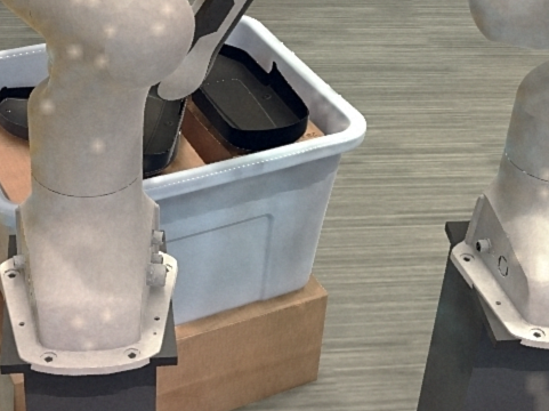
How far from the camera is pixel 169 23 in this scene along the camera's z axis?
0.967m

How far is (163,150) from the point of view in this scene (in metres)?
1.714

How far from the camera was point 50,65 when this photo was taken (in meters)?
1.496

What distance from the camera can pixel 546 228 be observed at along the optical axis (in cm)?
120.6

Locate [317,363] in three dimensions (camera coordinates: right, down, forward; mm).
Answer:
(75, 274, 2010)

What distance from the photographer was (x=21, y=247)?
1.226 metres

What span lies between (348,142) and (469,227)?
0.431 metres

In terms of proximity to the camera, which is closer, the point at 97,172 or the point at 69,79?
the point at 69,79

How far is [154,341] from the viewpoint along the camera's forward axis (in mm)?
1158

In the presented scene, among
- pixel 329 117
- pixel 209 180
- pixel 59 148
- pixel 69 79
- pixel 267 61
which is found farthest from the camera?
pixel 267 61

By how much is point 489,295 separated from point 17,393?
0.783 metres

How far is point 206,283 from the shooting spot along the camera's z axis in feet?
5.846

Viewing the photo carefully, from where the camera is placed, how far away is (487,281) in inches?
49.95

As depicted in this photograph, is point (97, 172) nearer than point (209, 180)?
Yes

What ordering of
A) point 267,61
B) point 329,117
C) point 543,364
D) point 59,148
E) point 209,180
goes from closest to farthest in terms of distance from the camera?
point 59,148 → point 543,364 → point 209,180 → point 329,117 → point 267,61

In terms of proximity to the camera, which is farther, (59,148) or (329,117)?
(329,117)

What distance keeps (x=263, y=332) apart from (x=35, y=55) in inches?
22.74

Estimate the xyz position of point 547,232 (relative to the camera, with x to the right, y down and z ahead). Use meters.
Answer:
(0.285, 0.028, 1.205)

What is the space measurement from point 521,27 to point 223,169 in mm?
626

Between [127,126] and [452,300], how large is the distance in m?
0.501

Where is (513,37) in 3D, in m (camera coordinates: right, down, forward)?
(0.228, -0.161, 1.095)

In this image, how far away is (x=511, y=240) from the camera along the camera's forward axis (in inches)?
48.16

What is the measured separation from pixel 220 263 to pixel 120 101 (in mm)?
753
